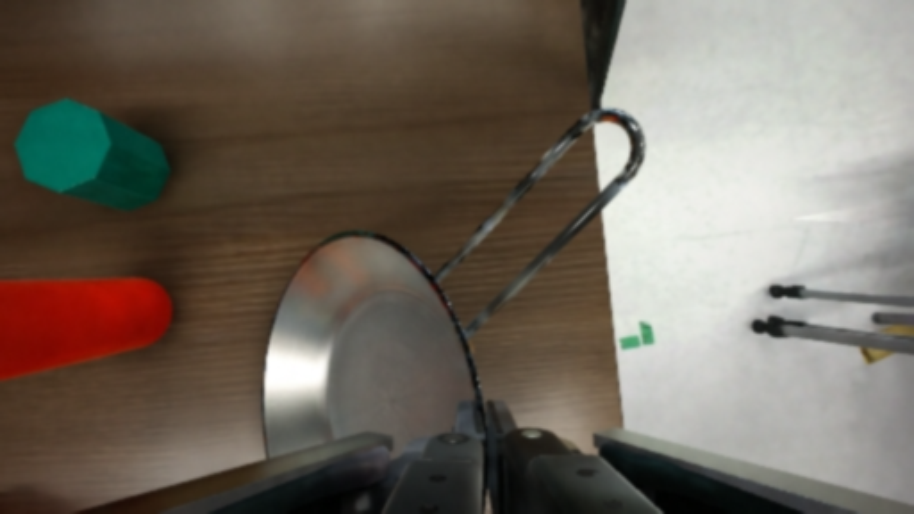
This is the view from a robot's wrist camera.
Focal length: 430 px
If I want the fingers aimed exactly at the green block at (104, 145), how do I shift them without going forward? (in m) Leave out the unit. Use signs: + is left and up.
0.154, 0.106
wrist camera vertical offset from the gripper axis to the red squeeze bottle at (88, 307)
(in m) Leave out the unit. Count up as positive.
0.039
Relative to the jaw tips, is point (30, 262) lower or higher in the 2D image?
higher
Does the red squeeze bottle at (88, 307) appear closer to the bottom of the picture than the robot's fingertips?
no
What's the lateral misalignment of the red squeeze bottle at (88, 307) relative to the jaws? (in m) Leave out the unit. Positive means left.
0.149
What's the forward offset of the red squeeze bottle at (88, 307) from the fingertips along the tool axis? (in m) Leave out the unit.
0.031
